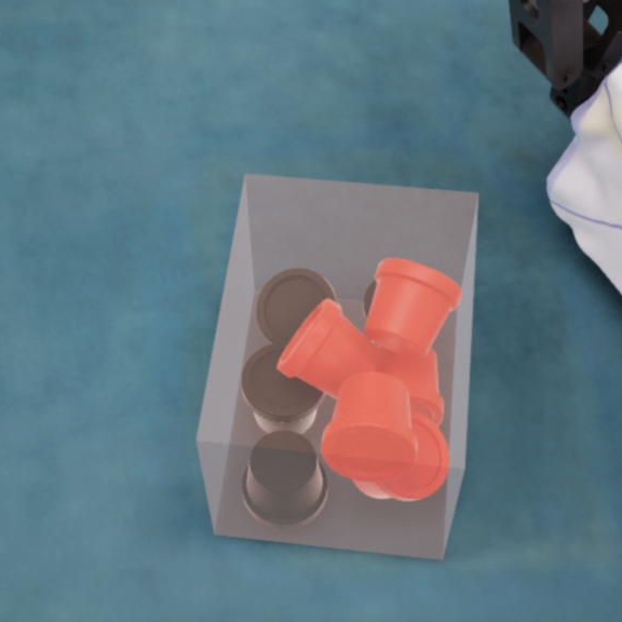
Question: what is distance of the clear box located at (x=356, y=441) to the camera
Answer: Roughly 37.2 cm from the viewpoint.

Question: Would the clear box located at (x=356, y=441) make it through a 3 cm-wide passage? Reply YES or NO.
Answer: NO

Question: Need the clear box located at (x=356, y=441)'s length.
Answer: I'd put the clear box located at (x=356, y=441) at 13.1 cm.

